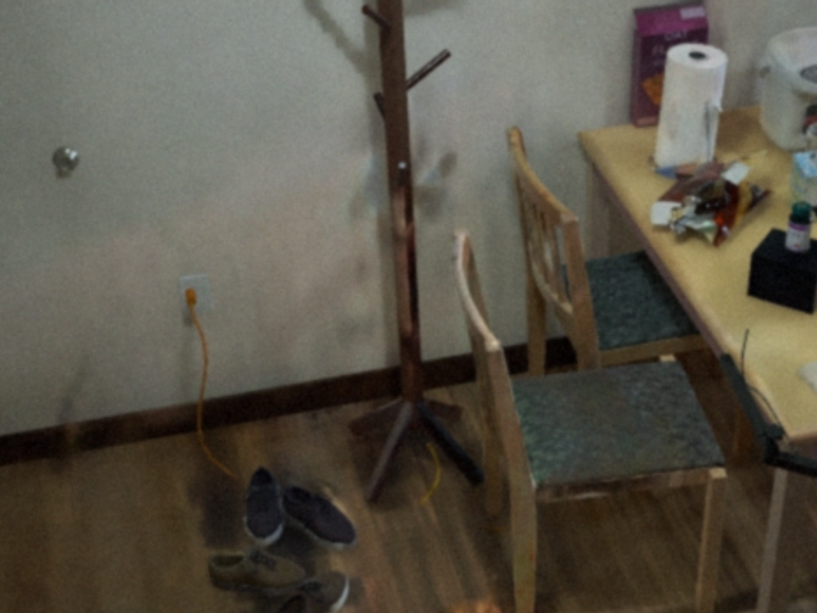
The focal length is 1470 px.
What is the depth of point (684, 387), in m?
3.46
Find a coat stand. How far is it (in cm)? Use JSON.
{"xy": [391, 49], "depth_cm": 323.9}
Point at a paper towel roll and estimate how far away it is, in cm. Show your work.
Pixel: (677, 144)
Edge pixels: (680, 173), (698, 44)
Size in the image = √((698 − 680)² + (173 − 44)²) = 130 px
Actual size ≈ 31.2 cm
Distance from the camera = focal length × actual size ÷ size in the image = 1470 × 31.2 ÷ 130 = 352.8 cm
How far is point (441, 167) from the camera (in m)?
3.83
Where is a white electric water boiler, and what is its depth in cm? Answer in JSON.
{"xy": [805, 93], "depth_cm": 357.8}
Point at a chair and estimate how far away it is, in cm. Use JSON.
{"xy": [579, 450], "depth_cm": 327.2}
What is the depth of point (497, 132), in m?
3.81
